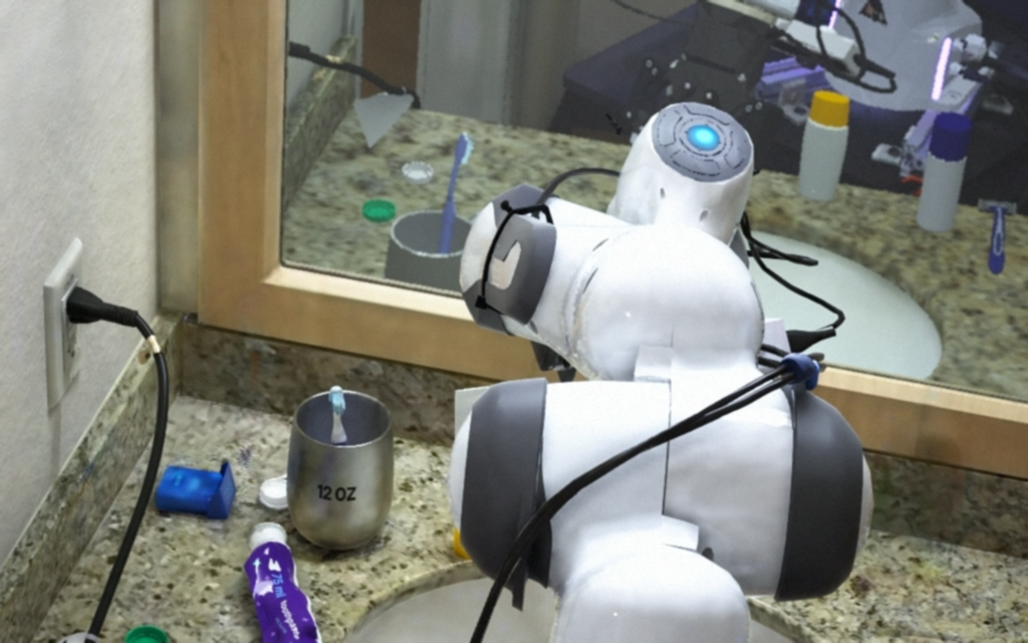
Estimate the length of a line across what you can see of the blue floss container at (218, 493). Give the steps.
Physical size ~ 6.7 cm
Opposite edges: (156, 491), (235, 491)
Size in the image = 235 - 156 = 79 px
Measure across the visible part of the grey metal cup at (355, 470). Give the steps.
Physical size ~ 8.6 cm
Opposite edges: (287, 470), (394, 470)
Size in the image = 394 - 287 = 107 px
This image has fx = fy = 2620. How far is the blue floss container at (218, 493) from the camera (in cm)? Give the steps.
Depth = focal length * physical size / size in the image = 2620 * 6.7 / 79 = 222.2 cm
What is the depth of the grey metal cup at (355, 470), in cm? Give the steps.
Depth = focal length * physical size / size in the image = 2620 * 8.6 / 107 = 210.6 cm
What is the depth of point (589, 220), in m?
1.722
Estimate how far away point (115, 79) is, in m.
2.035
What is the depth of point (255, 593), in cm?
204.0
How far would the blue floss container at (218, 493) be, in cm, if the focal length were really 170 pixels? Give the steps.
Depth = focal length * physical size / size in the image = 170 * 6.7 / 79 = 14.4 cm
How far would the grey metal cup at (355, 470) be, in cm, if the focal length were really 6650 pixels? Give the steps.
Depth = focal length * physical size / size in the image = 6650 * 8.6 / 107 = 534.5 cm
